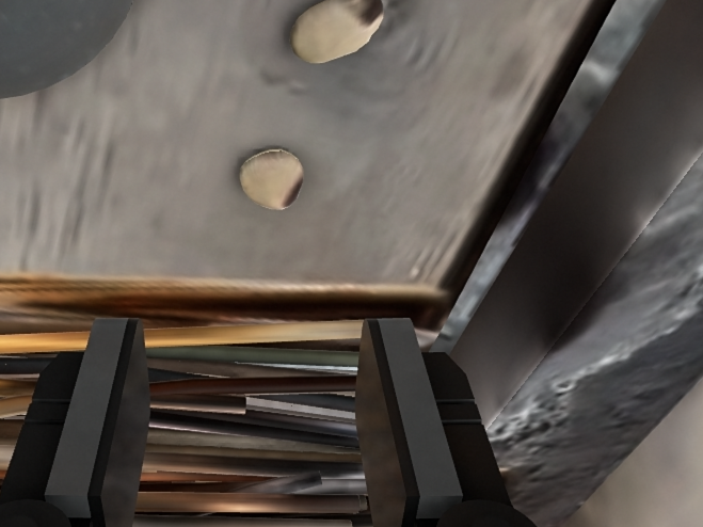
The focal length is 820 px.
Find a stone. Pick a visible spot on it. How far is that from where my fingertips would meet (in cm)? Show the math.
Where the fingertips would meet: at (252, 387), depth ≈ 12.7 cm
Stone: at (357, 15), depth ≈ 20.7 cm
Ahead = object depth − fingertip depth = 20.7 − 12.7 = 8.0 cm
Right of the fingertips ≈ 2.7 cm
Down from the fingertips ≈ -8.8 cm
Total distance = √(ahead² + right² + down²) = √(8.0² + 2.7² + (-8.8)²) = 12.2 cm
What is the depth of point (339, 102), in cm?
23.5
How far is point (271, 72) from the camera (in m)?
0.228
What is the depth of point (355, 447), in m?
0.282
